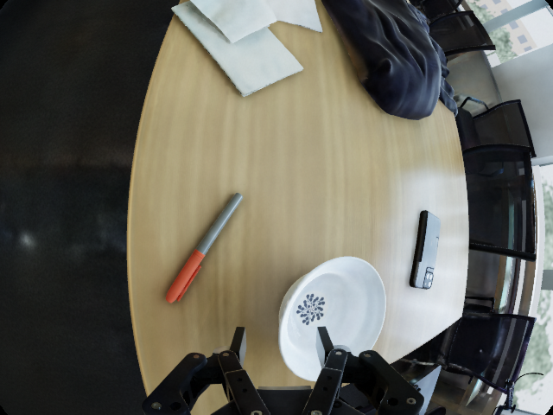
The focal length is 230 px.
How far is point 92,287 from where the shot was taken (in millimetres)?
721

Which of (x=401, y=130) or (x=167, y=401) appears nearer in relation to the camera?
(x=167, y=401)

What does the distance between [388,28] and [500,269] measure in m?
1.58

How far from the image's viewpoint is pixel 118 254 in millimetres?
787

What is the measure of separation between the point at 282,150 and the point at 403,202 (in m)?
0.24

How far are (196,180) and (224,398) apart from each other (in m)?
0.27

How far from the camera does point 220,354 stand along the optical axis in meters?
0.13

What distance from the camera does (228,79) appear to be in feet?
0.87

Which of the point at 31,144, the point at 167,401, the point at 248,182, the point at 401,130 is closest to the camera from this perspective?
the point at 167,401

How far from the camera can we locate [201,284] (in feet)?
0.77

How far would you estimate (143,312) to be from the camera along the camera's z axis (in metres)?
0.20

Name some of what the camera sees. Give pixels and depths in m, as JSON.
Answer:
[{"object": "pen", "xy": [223, 217], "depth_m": 0.239}, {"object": "phone", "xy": [427, 220], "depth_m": 0.381}, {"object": "navy jacket", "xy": [403, 42], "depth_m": 0.342}, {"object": "paper towel", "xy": [255, 60], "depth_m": 0.271}]

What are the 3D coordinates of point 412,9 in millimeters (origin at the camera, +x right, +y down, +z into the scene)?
(403, -584, 432)

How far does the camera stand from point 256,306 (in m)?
0.26

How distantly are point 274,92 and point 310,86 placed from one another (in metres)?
0.07

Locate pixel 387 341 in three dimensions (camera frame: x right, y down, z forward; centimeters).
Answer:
(19.9, 24.0, 33.8)

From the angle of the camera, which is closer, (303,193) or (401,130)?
(303,193)

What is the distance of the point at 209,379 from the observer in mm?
118
